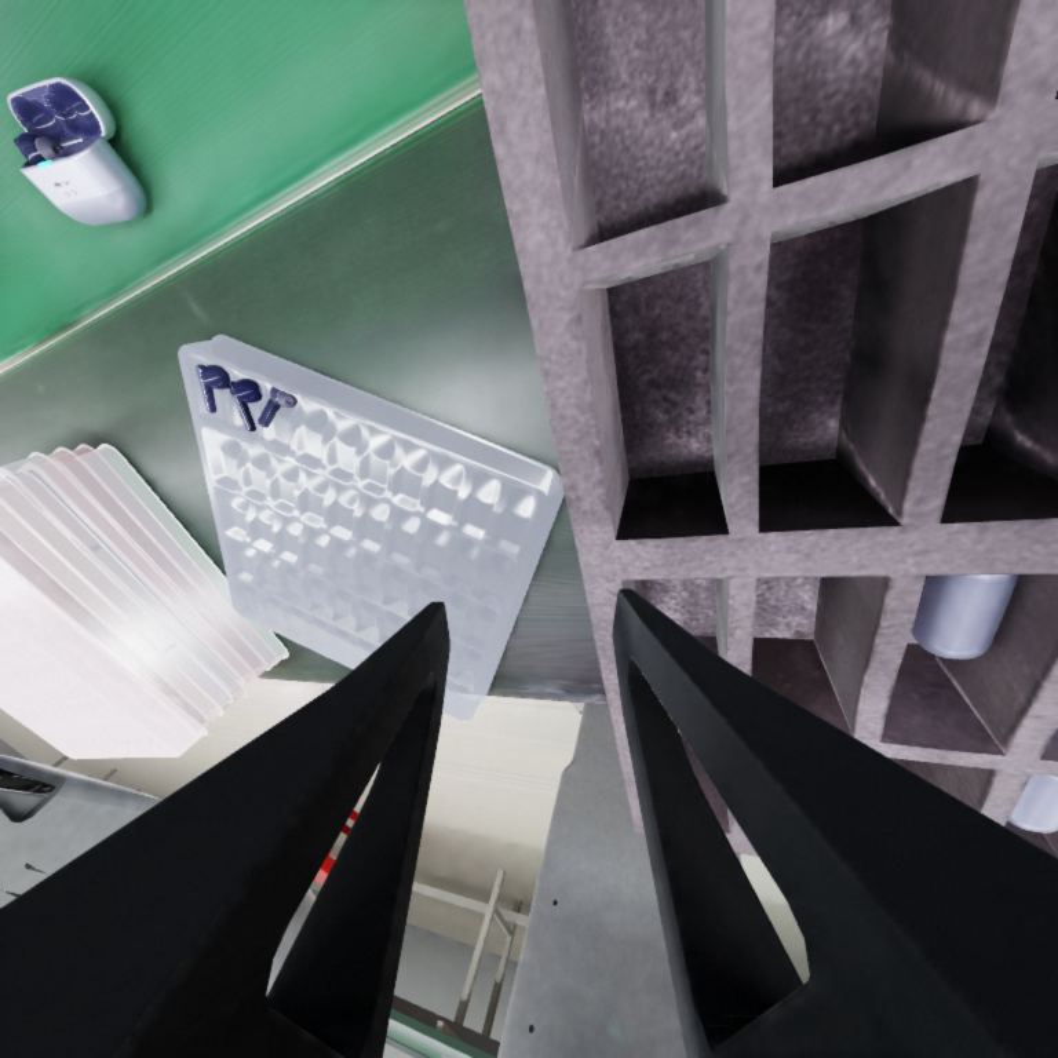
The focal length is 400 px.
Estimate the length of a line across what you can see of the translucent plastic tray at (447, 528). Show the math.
True size ≈ 25.6 cm
Edge pixels: (203, 471), (523, 600)
Size in pixels = √((523 − 203)² + (600 − 471)²) = 345 px
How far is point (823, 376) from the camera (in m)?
0.17
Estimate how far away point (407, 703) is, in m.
0.06
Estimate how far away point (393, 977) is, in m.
0.06
